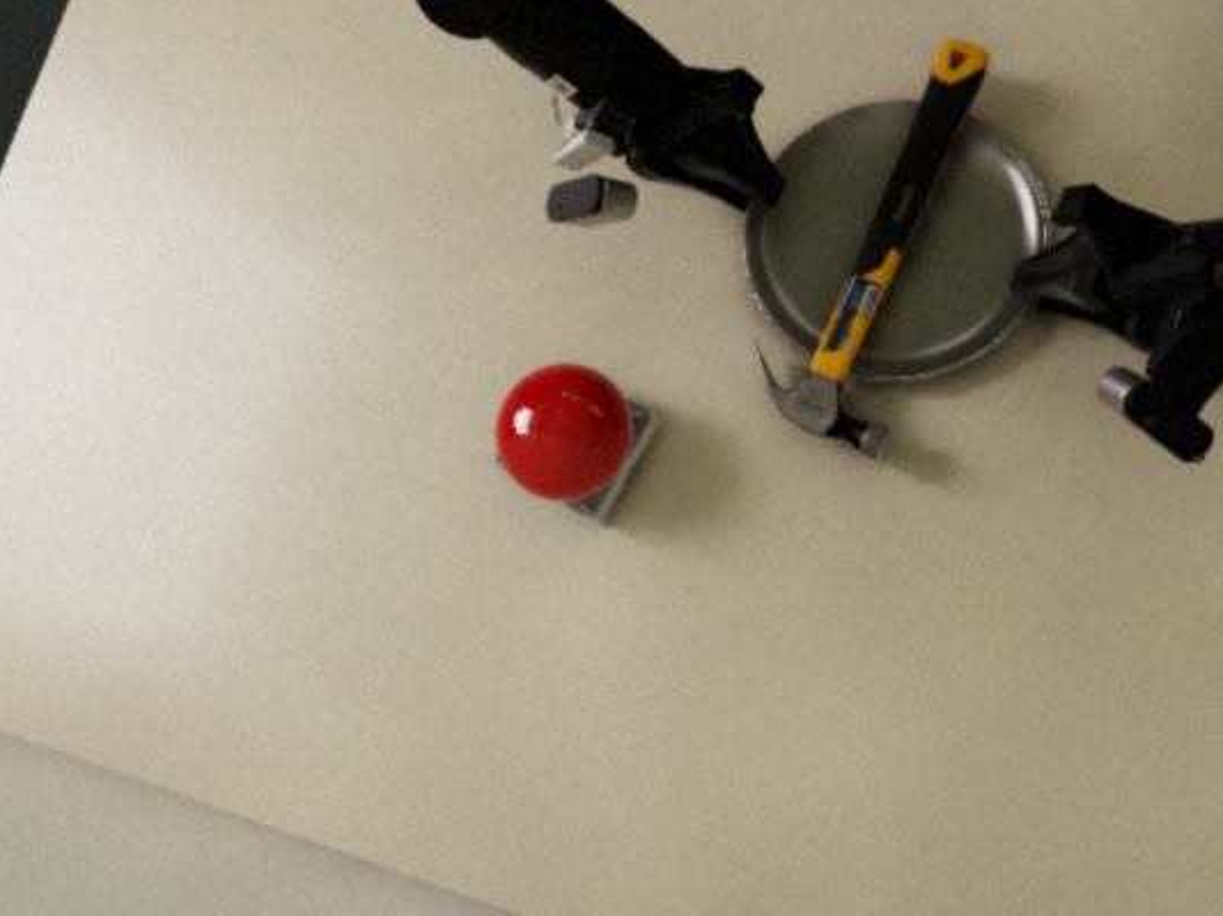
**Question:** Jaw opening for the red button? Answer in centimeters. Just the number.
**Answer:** 9.5

